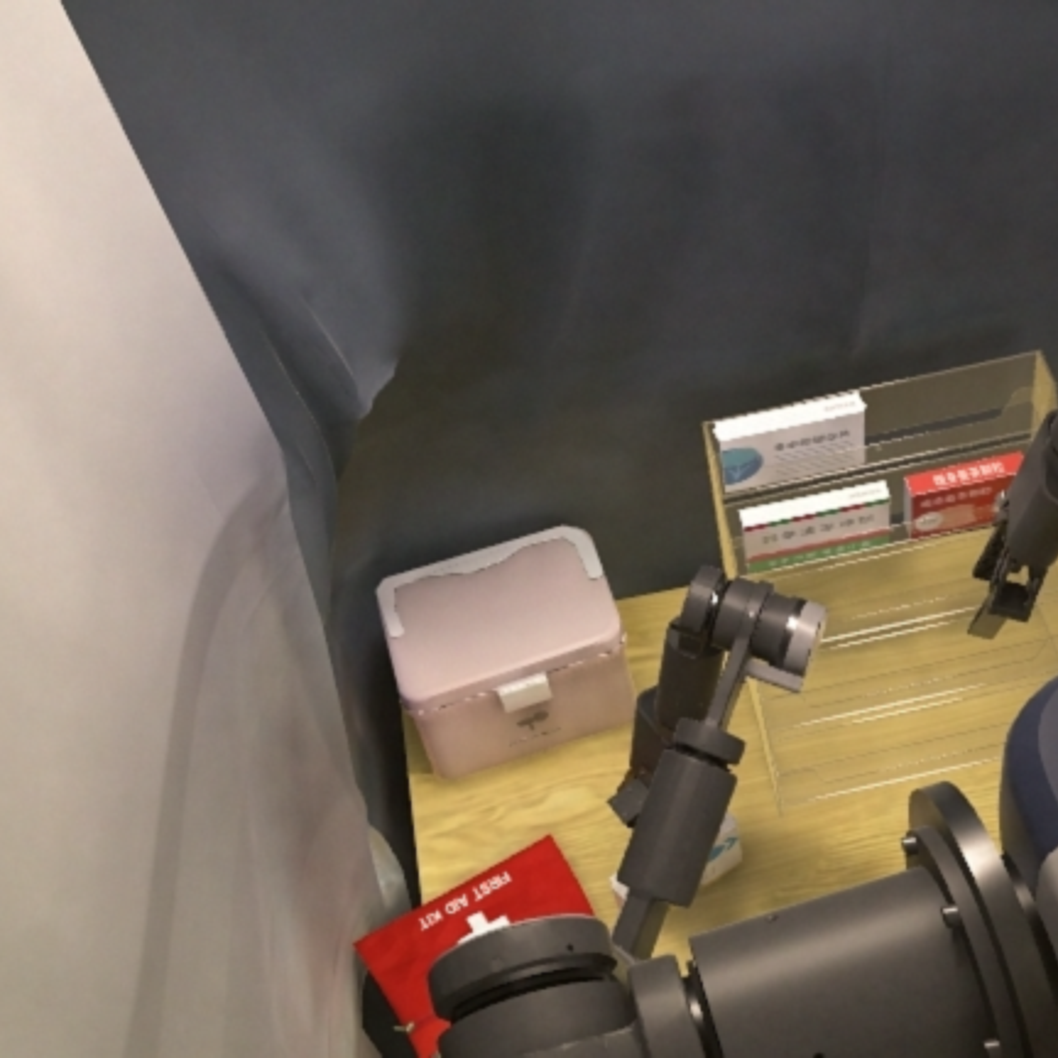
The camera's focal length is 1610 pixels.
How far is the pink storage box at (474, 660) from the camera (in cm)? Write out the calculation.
True span: about 21.9 cm
Edges: (397, 686), (619, 614)
Span in the image = sqrt((619 - 397)^2 + (686 - 614)^2) = 233 px
Depth = focal length * true span / span in the image = 1610 * 21.9 / 233 = 151.3 cm
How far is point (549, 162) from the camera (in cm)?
125.2
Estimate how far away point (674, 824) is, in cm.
115.1
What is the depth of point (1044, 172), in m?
1.331
